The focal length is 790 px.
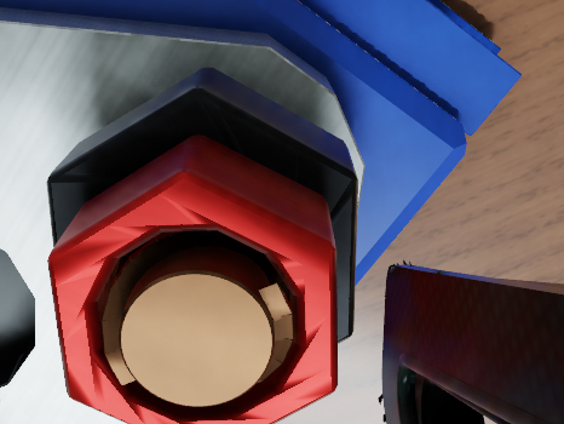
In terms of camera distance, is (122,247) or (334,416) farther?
(334,416)

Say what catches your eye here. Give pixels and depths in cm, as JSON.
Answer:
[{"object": "locknut", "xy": [239, 210], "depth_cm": 7.9}]

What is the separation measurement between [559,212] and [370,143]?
0.300 feet

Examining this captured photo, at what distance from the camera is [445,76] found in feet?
0.464

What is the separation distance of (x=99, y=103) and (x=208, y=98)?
0.033 meters

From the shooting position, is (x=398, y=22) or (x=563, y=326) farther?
(x=398, y=22)

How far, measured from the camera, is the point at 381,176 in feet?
0.459

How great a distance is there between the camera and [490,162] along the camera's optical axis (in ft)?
0.664

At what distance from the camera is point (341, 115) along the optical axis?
12.1cm

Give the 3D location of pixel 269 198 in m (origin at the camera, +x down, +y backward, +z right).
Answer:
(-0.001, -0.083, -0.001)

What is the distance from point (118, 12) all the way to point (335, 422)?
143 mm

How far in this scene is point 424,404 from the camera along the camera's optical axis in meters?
0.077

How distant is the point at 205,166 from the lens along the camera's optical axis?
0.269 ft

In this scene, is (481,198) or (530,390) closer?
(530,390)

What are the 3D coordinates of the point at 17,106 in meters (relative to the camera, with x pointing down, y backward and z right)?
(-0.016, -0.118, -0.040)

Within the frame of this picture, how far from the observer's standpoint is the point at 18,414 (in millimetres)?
137

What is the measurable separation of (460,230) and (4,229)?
12.4cm

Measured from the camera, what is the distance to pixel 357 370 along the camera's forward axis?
222 mm
